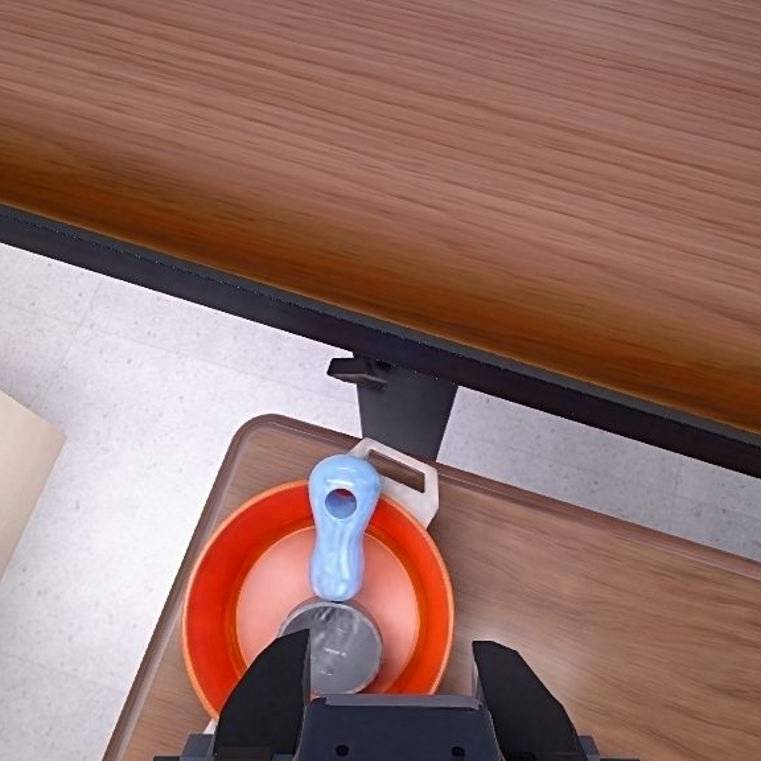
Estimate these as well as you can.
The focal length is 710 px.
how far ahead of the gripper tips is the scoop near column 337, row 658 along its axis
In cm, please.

6.3 cm

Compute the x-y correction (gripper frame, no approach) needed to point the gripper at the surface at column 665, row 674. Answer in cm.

9.7 cm to the right and 4.0 cm down

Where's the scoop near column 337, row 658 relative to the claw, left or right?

left

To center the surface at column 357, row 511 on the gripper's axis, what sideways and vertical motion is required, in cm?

1.1 cm to the left and 2.9 cm up

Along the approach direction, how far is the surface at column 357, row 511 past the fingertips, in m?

0.041 m

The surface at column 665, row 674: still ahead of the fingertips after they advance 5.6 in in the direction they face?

nope

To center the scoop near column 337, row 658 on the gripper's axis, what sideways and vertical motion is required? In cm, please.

1.9 cm to the left and 3.2 cm down

